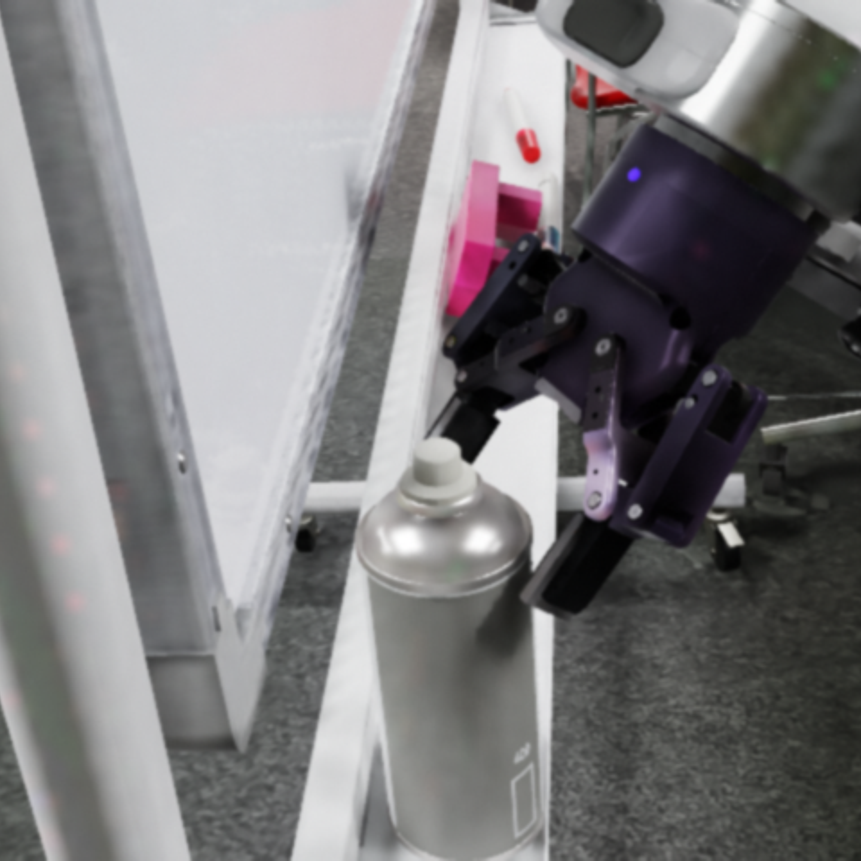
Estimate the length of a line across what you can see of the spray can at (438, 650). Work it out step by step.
True span ≈ 6.2 cm
Endpoints: (371, 653), (535, 646)
Apparent span = √((535 − 371)² + (653 − 646)²) = 164 px
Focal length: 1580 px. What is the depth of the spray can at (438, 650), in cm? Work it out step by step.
Depth = focal length × true span ÷ apparent span = 1580 × 6.2 ÷ 164 = 59.7 cm
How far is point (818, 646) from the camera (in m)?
1.690
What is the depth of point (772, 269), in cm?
53.7
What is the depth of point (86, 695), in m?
0.323
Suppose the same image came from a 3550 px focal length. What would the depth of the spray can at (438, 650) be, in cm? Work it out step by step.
Depth = focal length × true span ÷ apparent span = 3550 × 6.2 ÷ 164 = 134.2 cm
